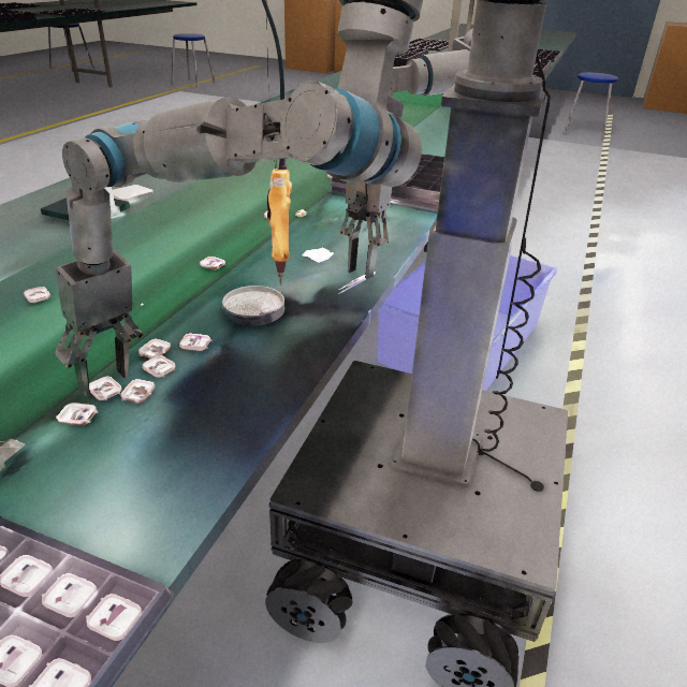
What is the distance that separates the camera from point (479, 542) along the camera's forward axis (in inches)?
46.69

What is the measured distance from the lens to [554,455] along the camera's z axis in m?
1.399

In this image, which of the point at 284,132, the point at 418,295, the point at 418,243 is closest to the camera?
the point at 284,132

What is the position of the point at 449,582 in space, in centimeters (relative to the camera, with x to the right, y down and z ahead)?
(22.8, 51.5, 129.6)

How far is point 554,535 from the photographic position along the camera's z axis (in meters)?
1.208

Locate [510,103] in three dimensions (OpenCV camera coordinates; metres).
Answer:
(0.249, -0.358, 0.898)

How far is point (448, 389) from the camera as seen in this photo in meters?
1.207

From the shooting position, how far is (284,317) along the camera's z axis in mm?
1134

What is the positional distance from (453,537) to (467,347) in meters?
0.382

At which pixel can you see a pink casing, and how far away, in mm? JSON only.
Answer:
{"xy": [83, 418], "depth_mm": 871}

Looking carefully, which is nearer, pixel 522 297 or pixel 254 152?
pixel 254 152

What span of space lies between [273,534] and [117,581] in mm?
688

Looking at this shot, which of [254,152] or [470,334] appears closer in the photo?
[254,152]

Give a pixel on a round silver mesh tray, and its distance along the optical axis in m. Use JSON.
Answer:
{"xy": [240, 303], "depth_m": 1.152}

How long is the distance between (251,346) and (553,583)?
0.707 meters

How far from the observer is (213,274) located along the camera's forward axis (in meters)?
1.268

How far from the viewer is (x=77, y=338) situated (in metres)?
0.803

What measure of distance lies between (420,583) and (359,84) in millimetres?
1037

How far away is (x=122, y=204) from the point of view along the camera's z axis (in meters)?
1.537

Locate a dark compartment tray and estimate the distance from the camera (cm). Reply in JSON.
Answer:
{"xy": [22, 613], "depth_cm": 60.6}
